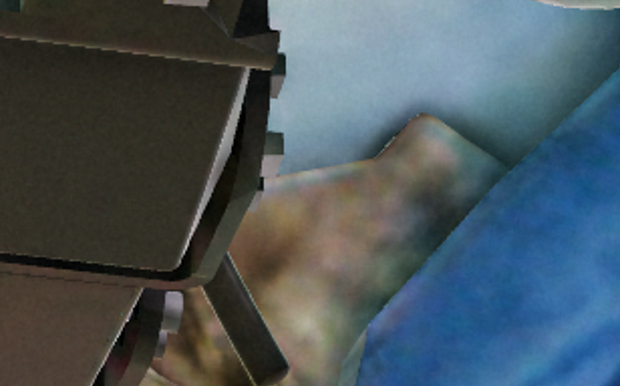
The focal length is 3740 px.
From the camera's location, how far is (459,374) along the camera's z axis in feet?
1.952

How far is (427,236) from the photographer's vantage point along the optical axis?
27.38 inches

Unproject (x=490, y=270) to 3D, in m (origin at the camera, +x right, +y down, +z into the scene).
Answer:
(0.030, 0.013, 0.624)

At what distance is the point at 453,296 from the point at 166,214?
30.3cm

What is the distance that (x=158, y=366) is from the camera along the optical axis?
2.159ft

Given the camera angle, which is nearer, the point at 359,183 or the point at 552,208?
the point at 552,208

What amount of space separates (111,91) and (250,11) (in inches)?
0.57

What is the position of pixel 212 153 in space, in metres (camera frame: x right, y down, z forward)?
(-0.008, -0.003, 0.310)

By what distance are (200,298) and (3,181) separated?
0.354 meters

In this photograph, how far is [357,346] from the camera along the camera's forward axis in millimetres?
612

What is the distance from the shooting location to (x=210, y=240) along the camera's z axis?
0.322 m

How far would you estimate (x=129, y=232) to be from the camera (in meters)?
0.317

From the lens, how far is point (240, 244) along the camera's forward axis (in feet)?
2.231

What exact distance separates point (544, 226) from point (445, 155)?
6.4 cm

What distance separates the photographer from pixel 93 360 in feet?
1.142
